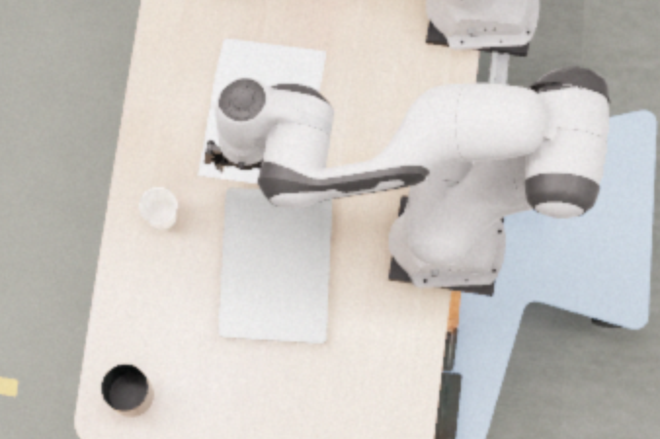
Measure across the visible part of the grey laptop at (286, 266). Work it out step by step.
True span ≈ 21.0 cm
Endpoints: (222, 263), (329, 268)
Span in pixels = √((329 - 222)² + (268 - 263)²) = 107 px
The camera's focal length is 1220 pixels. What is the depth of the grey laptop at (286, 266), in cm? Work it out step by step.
Distance = focal length · true span / span in pixels = 1220 · 21.0 / 107 = 239.4 cm
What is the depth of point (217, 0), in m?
2.525
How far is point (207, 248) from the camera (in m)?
2.425
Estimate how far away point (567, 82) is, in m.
1.709
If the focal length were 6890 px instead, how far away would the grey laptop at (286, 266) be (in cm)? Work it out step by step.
Distance = focal length · true span / span in pixels = 6890 · 21.0 / 107 = 1352.2 cm
